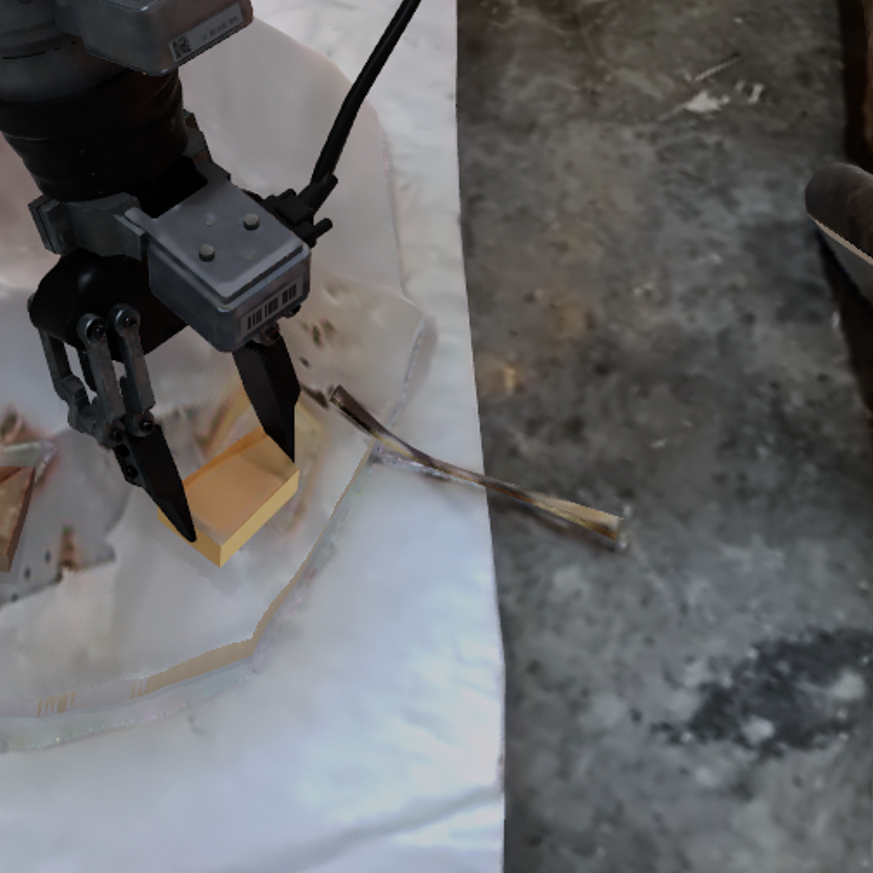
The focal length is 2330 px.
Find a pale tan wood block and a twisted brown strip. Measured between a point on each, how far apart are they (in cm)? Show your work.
Pale tan wood block: at (227, 499), depth ~ 89.1 cm
Twisted brown strip: at (596, 523), depth ~ 98.1 cm
Gap in the image plane ~ 15.0 cm
Depth gap = 98.1 - 89.1 = 9.0 cm
Straight-line distance = sqrt(gap in the image plane**2 + depth gap**2) = sqrt(15.0**2 + 9.0**2) = 17.5 cm
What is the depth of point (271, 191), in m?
0.99
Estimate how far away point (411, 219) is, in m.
1.07
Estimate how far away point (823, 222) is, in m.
1.04
